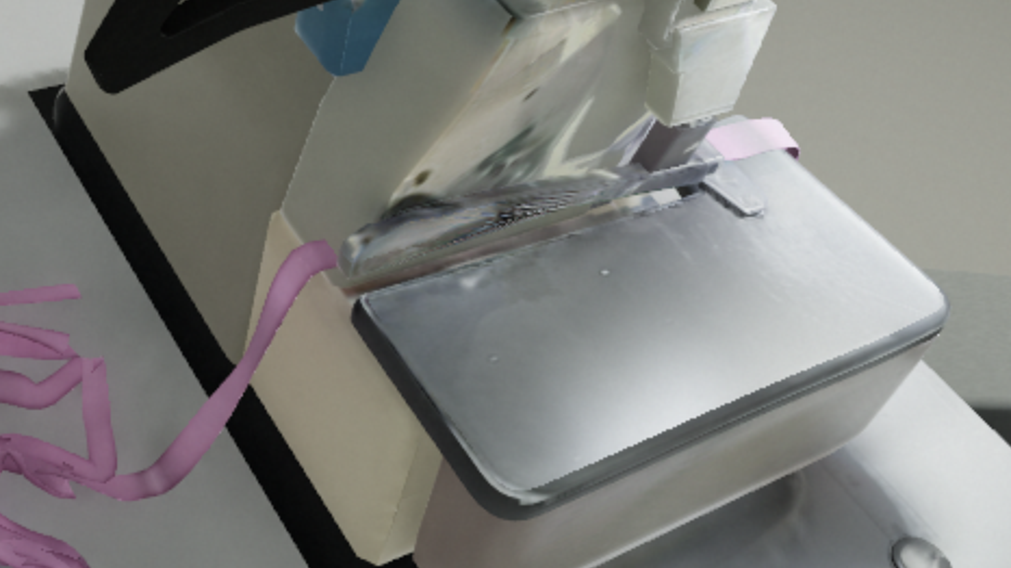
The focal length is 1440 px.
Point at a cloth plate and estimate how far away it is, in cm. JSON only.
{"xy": [662, 406], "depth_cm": 48.4}
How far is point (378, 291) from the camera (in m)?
0.503
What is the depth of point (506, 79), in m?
0.458
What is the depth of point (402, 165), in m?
0.477
